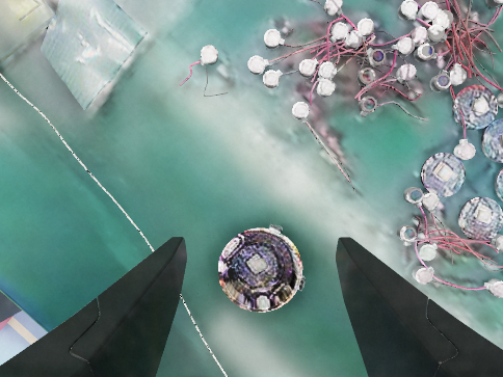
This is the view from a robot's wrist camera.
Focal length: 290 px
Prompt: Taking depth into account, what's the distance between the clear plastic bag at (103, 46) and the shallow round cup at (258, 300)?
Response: I'd say 5.5 in.

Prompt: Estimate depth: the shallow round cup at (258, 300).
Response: I'd estimate 5.4 in.

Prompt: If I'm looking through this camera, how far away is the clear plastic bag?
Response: Close to 5.3 in.

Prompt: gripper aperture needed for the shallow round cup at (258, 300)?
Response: Approximately 1.5 in.

